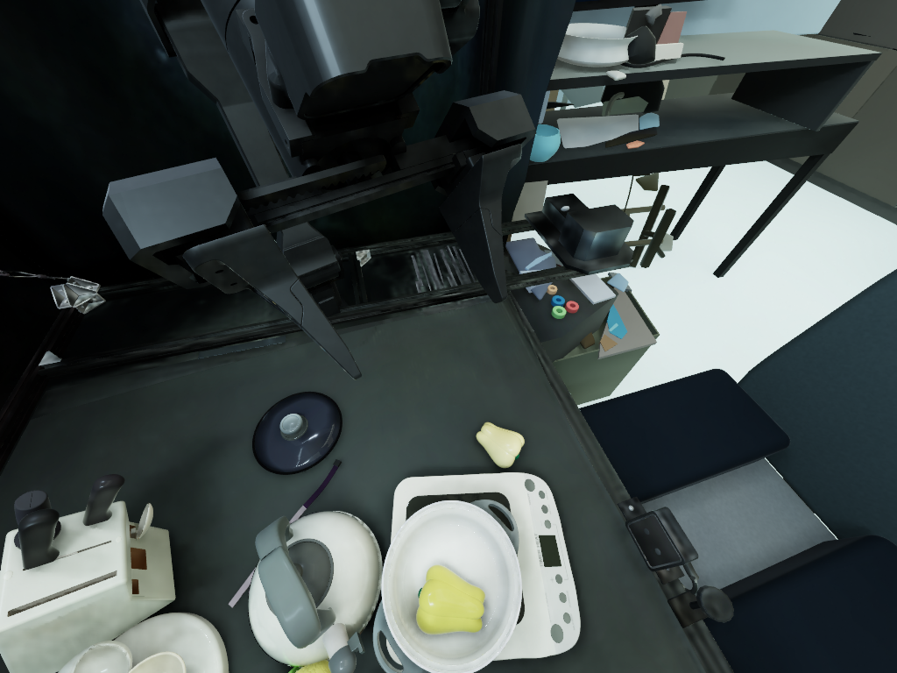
What's the yellow vegetable seen at [462, 612]'s width in inches?
Answer:
2.3 inches wide.
Camera distance of the pot lid seen at [295, 421] in inches?
Answer:
Estimated at 16.6 inches.
The white bowl seen at [604, 40] from the white toy kettle seen at [340, 620], distance in inches?
Answer:
Close to 45.7 inches.
please estimate depth for the toy kitchen knife seen at [35, 550]
I need it in inches.
Answer:
It's 9.2 inches away.
